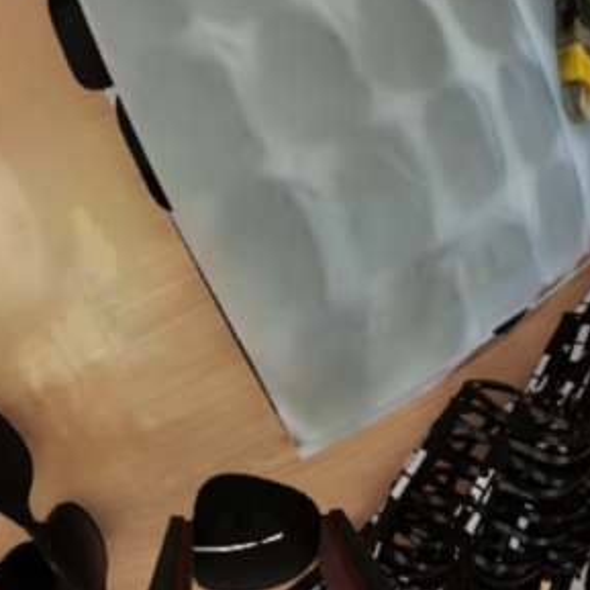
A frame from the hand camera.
Query: How far is point x=221, y=297 from me, looking through this camera?
A. 7.3cm
B. 16.0cm
C. 1.5cm
D. 3.4cm
Result: B.
Query: Need to know if point x=588, y=11 is further from the camera than point x=382, y=580.
A. No
B. Yes
Result: B.
Query: Work out how far point x=399, y=356 is from the camera's viewpoint.
A. 19.1cm
B. 27.2cm
Result: A.
Query: In this picture, how far from the camera is point x=529, y=113?
A. 10.8cm
B. 19.3cm
C. 3.4cm
D. 6.0cm
Result: B.
